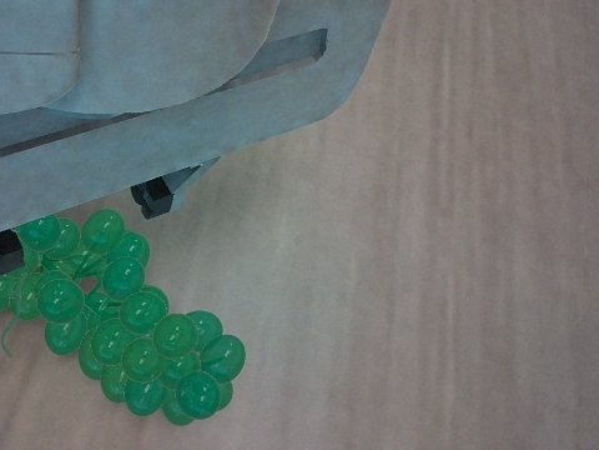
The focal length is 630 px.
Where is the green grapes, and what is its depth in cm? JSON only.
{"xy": [142, 353], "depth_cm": 22.5}
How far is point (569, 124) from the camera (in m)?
0.438
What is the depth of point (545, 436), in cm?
31.5
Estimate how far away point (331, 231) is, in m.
0.352
